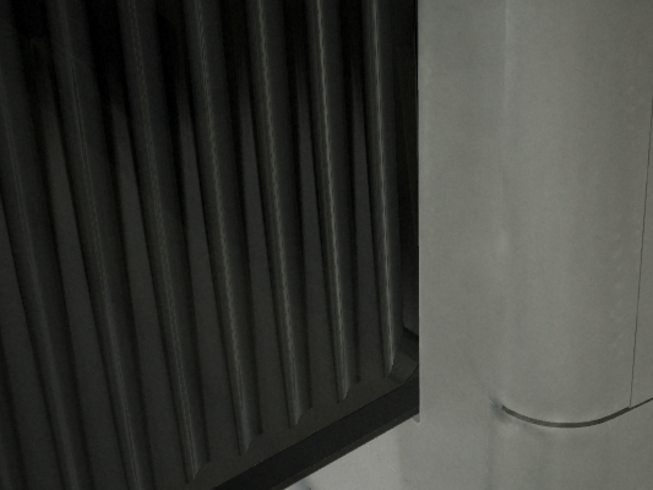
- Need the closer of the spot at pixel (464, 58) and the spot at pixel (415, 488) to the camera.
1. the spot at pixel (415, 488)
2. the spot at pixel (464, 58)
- 2
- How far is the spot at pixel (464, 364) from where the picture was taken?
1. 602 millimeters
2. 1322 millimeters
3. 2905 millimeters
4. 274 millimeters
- 4
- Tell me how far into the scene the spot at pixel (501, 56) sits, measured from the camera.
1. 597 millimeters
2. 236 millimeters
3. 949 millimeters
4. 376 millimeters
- 2
